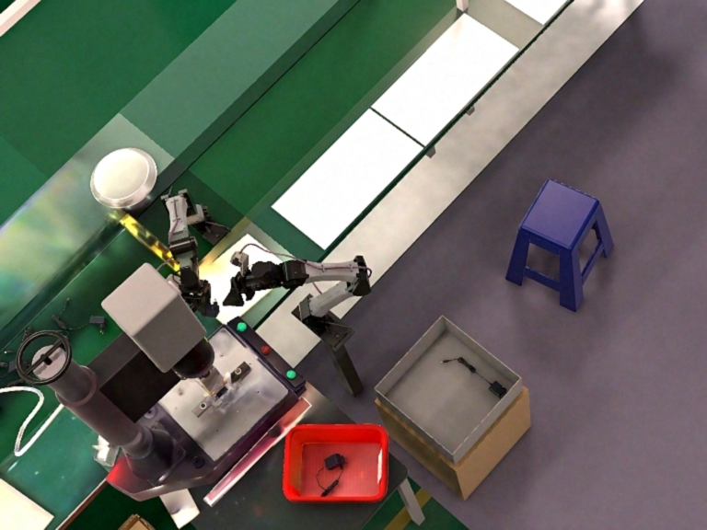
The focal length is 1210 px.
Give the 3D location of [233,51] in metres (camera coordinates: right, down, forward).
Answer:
(-0.479, -0.854, 4.830)

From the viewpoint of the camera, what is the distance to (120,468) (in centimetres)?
408.6

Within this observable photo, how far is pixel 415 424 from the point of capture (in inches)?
167.59

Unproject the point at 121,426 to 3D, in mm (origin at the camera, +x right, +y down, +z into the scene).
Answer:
(-697, 486, 3644)

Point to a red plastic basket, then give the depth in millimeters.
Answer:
(362, 478), 4028 millimeters

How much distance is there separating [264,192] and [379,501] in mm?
1260

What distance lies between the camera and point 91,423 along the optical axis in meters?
3.542

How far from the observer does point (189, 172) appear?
182.29 inches

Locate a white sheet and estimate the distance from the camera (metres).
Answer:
[425,105], 4.584 metres

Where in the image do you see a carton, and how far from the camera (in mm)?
(513, 429), 4582 mm

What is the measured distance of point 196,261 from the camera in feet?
12.966

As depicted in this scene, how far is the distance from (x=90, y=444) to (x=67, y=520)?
0.268 metres

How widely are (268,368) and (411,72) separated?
131.0 centimetres

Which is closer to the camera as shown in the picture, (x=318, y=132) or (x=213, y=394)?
(x=213, y=394)

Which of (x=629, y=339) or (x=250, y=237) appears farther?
(x=629, y=339)

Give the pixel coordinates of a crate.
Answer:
[450,388]

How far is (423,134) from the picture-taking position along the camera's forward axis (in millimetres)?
4532

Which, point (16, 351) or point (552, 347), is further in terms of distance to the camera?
point (552, 347)

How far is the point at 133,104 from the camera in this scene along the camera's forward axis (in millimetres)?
4797

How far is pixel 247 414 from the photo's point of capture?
4.088m

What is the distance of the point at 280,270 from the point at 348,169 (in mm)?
776
